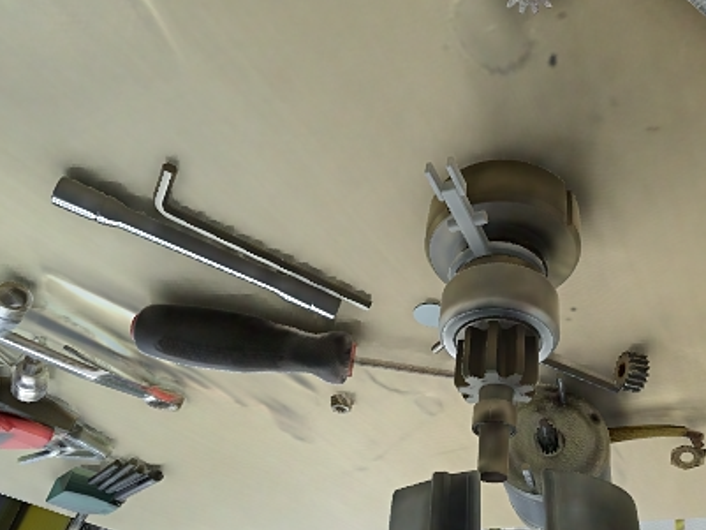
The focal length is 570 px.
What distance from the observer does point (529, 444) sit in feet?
0.982

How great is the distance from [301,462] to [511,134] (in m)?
0.356

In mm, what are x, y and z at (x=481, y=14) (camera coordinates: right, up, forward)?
(41, 72, 176)

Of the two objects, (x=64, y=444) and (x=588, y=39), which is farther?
(x=64, y=444)

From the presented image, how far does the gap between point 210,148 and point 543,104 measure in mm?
124

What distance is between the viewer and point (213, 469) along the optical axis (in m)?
0.515

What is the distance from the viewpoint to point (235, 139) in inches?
9.17

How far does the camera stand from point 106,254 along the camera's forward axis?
30.3 cm

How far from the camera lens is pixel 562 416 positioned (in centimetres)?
30.3

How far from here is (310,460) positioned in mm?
467

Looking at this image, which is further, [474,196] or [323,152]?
[323,152]

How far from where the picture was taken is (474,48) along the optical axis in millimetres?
183

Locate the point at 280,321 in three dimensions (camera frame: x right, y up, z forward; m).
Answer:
(-0.032, -0.032, 0.318)

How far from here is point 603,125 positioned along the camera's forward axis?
190 millimetres

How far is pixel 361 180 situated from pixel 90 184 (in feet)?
0.367

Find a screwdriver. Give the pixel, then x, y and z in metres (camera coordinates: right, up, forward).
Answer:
(162,333), at (-0.085, -0.037, 0.302)

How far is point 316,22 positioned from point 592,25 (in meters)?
0.083
